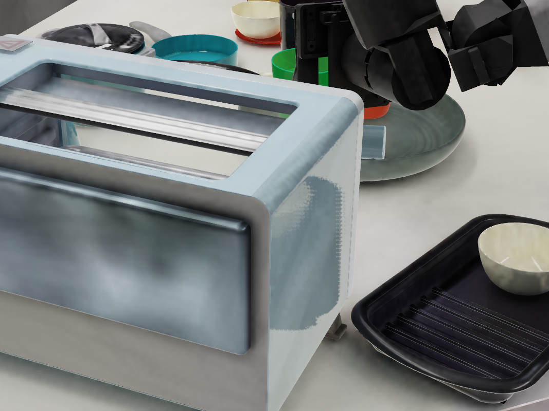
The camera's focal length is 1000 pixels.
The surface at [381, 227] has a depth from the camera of 37.6 inches.
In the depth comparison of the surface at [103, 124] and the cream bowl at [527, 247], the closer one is the surface at [103, 124].
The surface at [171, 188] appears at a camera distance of 23.8 inches.
